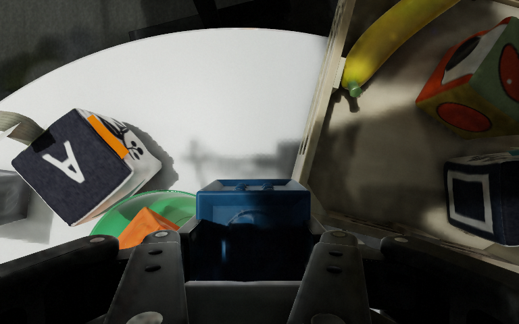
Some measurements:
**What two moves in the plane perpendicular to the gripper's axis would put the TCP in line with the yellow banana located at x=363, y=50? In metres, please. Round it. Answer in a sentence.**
In gripper coordinates, pointing the fingers straight at the yellow banana located at x=363, y=50 calls for a shift of 0.11 m right and 0.15 m up.

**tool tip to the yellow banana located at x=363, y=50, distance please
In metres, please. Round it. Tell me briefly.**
Around 0.22 m to the yellow banana located at x=363, y=50.

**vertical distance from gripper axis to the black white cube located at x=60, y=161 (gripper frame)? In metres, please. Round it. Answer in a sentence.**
Nudge it 0.04 m up.

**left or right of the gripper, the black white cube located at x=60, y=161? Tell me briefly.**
Left, as far as I can tell.

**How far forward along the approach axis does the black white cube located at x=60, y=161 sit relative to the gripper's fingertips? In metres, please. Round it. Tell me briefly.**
Something like 0.09 m.

